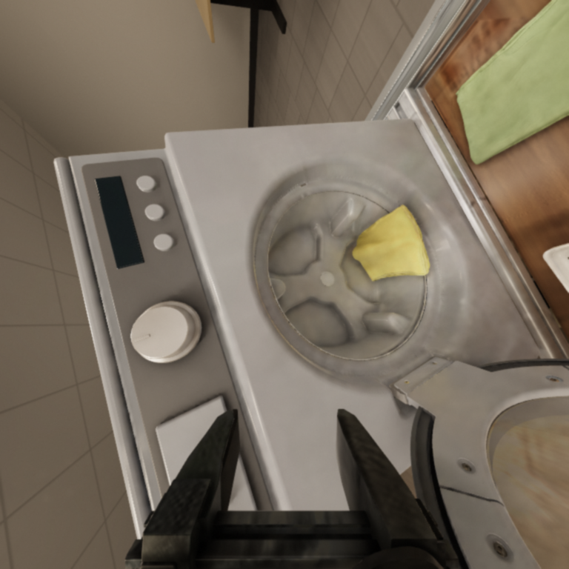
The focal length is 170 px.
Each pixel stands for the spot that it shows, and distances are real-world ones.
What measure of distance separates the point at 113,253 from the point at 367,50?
186.1cm

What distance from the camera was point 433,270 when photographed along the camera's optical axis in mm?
248

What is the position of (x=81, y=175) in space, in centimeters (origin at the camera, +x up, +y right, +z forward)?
(10.3, -19.1, 16.4)

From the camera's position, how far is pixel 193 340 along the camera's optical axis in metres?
0.147

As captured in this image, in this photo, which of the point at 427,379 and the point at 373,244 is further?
the point at 373,244

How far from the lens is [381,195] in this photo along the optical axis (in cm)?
25.6

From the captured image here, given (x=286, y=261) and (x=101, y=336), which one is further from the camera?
(x=286, y=261)

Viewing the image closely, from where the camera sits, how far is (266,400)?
0.141 m

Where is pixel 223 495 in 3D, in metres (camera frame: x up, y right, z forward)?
(-0.084, -0.024, 0.069)

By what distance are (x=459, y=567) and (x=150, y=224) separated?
0.950ft

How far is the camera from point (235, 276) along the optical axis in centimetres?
15.7

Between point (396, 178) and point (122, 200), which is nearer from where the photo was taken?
point (122, 200)

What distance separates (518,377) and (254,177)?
302 mm

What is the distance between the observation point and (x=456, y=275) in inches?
9.01

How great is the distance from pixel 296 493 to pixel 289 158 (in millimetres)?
310

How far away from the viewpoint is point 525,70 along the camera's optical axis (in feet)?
0.619

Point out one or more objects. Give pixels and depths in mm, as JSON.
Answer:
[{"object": "yellow cloth", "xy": [406, 248], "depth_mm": 254}, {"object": "washing machine dial", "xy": [152, 338], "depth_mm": 130}]

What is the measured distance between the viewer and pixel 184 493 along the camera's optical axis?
0.059 meters
